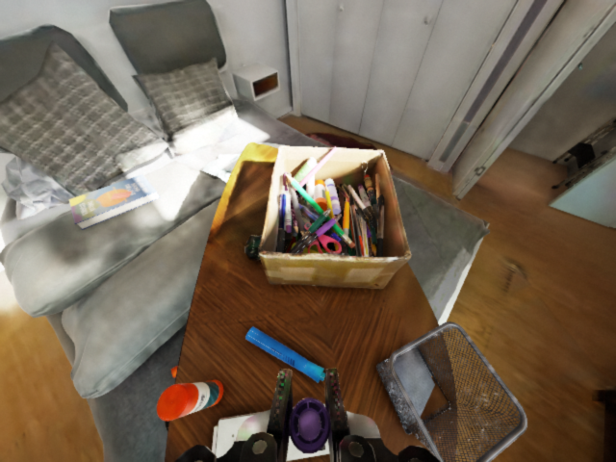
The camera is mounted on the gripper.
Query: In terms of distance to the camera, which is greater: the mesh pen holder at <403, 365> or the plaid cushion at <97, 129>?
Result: The plaid cushion
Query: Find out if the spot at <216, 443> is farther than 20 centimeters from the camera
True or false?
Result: True
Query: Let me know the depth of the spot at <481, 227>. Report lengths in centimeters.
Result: Approx. 102.8 centimeters
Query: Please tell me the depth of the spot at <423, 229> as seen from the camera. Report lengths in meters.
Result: Approx. 0.994 meters
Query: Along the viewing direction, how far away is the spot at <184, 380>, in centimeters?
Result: Approx. 28.4 centimeters
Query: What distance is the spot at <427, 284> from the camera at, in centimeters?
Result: Approx. 85.8 centimeters
